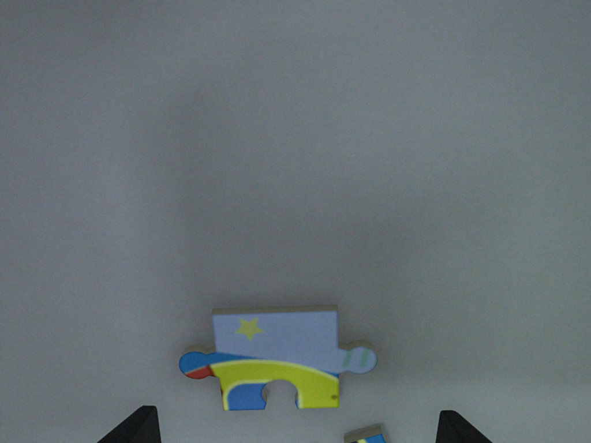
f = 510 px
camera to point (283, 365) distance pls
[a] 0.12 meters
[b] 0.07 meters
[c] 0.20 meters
[a]
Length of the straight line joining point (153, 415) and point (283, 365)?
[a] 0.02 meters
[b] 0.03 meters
[b]
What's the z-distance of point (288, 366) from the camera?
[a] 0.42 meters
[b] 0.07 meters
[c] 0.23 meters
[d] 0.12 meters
[d]
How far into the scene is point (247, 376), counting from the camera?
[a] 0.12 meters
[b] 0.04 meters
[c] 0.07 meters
[a]
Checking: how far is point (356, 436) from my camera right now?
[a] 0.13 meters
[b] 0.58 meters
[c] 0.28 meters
[a]
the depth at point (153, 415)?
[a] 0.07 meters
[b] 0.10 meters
[b]
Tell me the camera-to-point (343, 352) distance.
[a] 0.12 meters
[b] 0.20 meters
[a]
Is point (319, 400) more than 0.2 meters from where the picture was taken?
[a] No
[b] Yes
[a]
